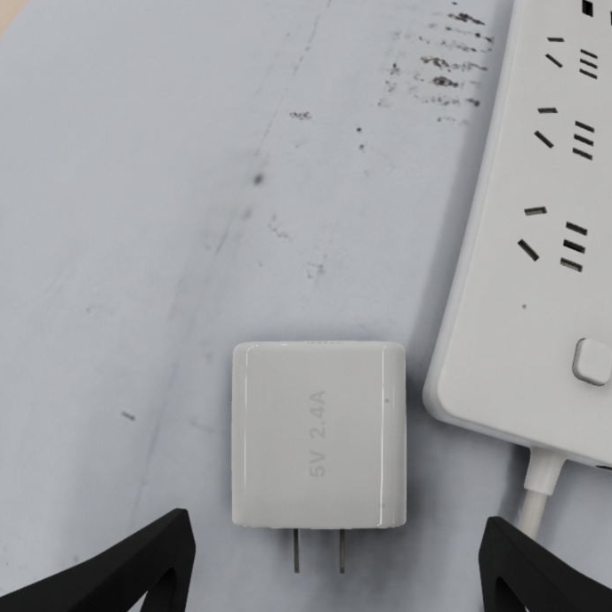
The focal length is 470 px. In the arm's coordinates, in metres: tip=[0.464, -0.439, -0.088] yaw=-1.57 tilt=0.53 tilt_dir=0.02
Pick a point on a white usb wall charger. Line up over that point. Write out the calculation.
White usb wall charger: pixel (326, 418)
Spot straight below the gripper: (338, 528)
Error right in the image: about -0.004 m
Error up in the image: about 0.029 m
Image right, in the arm's axes = (cos(yaw), sin(yaw)) = (cos(-1.57), sin(-1.57)) = (0.001, -1.000)
Image up, in the arm's axes = (-sin(yaw), cos(yaw)) = (1.000, 0.001)
Move = error right * image right + error up * image up = -0.004 * (0.001, -1.000) + 0.029 * (1.000, 0.001) = (0.029, 0.004) m
Goal = tip + move = (0.464, -0.439) + (0.029, 0.004) = (0.493, -0.435) m
Length of the move = sqrt(0.029^2 + 0.004^2) = 0.029 m
Already lined up (within 0.02 m)? 0.029 >= 0.02, so no
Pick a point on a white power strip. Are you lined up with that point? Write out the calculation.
White power strip: pixel (606, 71)
Spot straight below the gripper: (338, 528)
Error right in the image: about 0.100 m
Error up in the image: about 0.159 m
Image right, in the arm's axes = (cos(yaw), sin(yaw)) = (cos(-1.57), sin(-1.57)) = (0.001, -1.000)
Image up, in the arm's axes = (-sin(yaw), cos(yaw)) = (1.000, 0.001)
Move = error right * image right + error up * image up = 0.100 * (0.001, -1.000) + 0.159 * (1.000, 0.001) = (0.159, -0.100) m
Goal = tip + move = (0.464, -0.439) + (0.159, -0.100) = (0.623, -0.539) m
Length of the move = sqrt(0.159^2 + (-0.100)^2) = 0.188 m
Lined up (within 0.02 m)? 0.188 >= 0.02, so no
